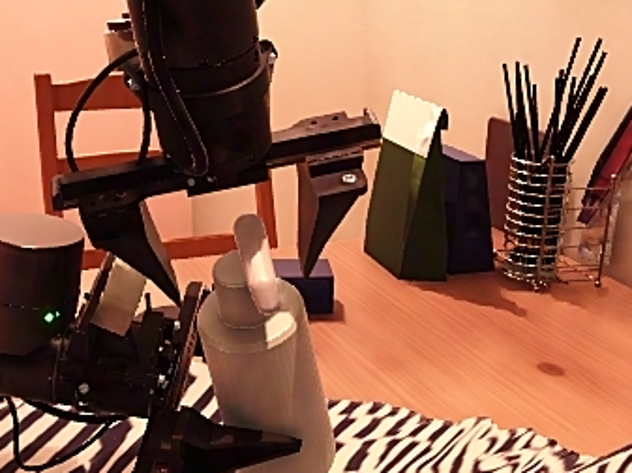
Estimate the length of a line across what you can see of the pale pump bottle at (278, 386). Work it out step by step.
Actual size ≈ 6.6 cm
Edges: (216, 401), (320, 377)
Apparent size = sqrt((320 - 216)^2 + (401 - 377)^2) = 107 px
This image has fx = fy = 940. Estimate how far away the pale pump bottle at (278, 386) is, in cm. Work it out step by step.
Depth = focal length * actual size / apparent size = 940 * 6.6 / 107 = 58.0 cm
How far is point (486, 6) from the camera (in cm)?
136.3
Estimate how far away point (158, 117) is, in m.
0.447
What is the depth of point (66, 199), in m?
0.471
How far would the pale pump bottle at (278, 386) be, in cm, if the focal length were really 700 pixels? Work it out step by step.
Depth = focal length * actual size / apparent size = 700 * 6.6 / 107 = 43.2 cm
